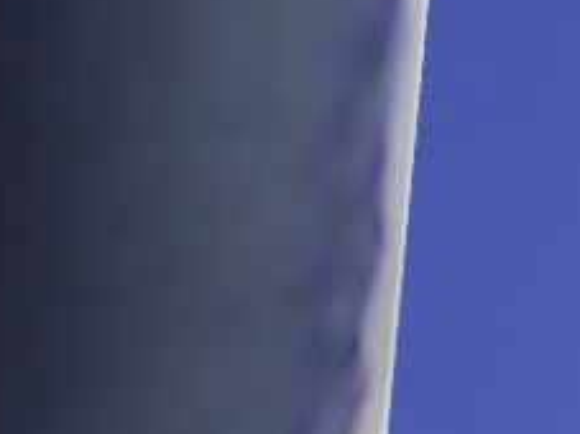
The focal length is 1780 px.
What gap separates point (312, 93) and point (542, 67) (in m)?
0.254

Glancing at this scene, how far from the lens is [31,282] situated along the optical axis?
3.48 inches

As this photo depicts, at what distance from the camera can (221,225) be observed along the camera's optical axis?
0.292ft

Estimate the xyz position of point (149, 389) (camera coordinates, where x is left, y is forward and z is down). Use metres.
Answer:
(0.007, 0.090, 0.009)

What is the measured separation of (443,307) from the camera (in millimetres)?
331

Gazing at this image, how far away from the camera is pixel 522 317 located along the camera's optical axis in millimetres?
344

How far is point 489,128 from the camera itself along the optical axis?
1.090 ft

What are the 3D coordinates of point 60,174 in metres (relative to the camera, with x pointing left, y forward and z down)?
(0.011, 0.087, -0.002)

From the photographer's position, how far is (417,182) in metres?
0.324

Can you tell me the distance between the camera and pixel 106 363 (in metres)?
0.089

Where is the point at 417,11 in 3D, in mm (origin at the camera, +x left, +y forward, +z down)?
(-7, 97, -11)

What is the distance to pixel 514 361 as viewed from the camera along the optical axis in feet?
1.129

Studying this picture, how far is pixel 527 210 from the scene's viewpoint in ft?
1.118
